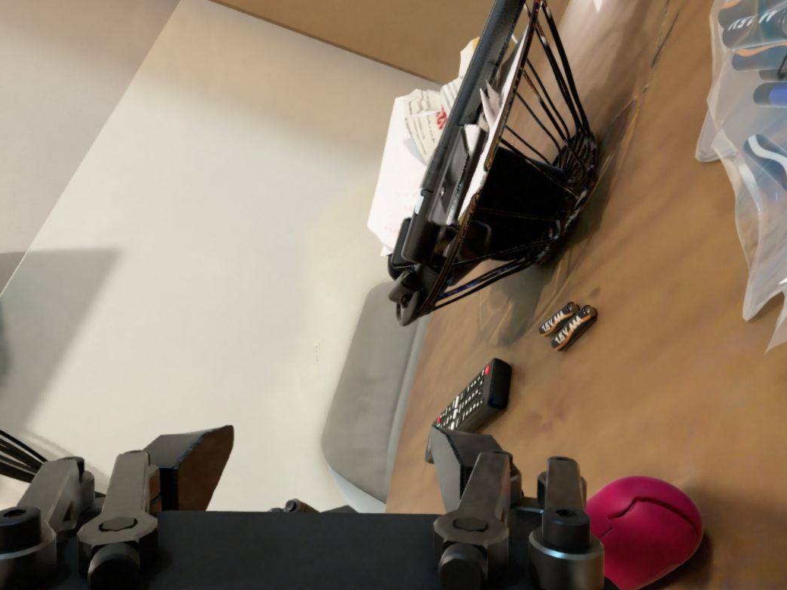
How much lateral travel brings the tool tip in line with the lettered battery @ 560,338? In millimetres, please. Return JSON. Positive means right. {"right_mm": 144}
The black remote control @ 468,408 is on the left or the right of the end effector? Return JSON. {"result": "right"}
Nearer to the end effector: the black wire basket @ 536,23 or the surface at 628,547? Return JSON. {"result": "surface at 628,547"}
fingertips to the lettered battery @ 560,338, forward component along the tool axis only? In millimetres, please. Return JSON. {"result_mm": 199}
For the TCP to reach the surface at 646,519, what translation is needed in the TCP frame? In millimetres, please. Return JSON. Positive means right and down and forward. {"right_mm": 112, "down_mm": 35, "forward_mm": 12}
